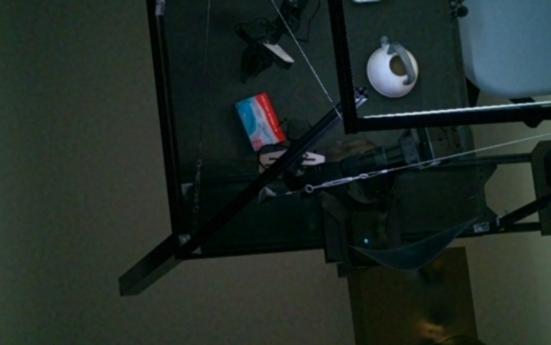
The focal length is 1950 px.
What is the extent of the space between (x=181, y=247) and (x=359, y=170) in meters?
0.500

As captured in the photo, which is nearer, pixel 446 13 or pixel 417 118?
pixel 417 118

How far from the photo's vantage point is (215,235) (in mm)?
4497

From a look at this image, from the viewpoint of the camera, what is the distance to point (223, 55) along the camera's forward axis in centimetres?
459.1

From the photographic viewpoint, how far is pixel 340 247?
14.890ft

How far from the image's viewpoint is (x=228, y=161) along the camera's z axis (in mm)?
4542

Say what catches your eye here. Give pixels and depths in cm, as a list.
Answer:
- white kettle (382,71): 462.5 cm

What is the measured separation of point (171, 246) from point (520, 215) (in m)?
0.813

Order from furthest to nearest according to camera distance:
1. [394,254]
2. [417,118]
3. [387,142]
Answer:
[387,142] > [394,254] > [417,118]

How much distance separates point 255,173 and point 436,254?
504mm

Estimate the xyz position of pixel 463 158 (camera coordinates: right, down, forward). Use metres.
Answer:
(0.449, -0.033, 4.679)

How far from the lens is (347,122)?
3248 mm

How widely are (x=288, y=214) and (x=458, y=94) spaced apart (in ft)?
1.746

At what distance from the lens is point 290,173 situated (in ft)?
14.148

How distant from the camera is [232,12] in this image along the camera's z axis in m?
4.620

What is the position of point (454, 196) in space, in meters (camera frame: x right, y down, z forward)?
(0.428, 0.057, 4.674)

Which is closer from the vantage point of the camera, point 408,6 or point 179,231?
point 179,231

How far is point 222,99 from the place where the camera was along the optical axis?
14.988ft
